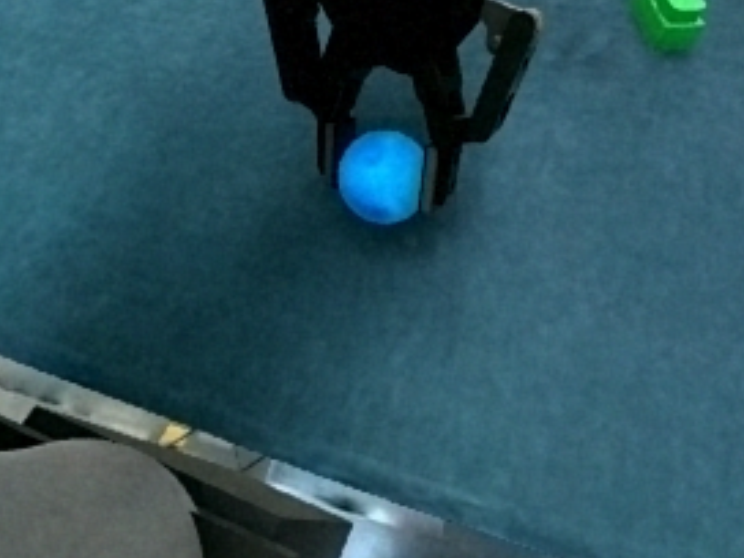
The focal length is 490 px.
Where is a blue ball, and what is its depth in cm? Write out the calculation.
Position in the image: (395, 184)
Endpoints: (381, 131), (381, 223)
Size in pixels = 223 - 131 = 92 px
True size ≈ 4.8 cm
Depth = focal length · true size / size in pixels = 490 · 4.8 / 92 = 25.6 cm
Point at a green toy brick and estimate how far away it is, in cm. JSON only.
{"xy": [666, 1], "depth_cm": 38.0}
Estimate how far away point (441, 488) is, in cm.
23.3
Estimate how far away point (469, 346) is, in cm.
26.9
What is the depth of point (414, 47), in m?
0.219
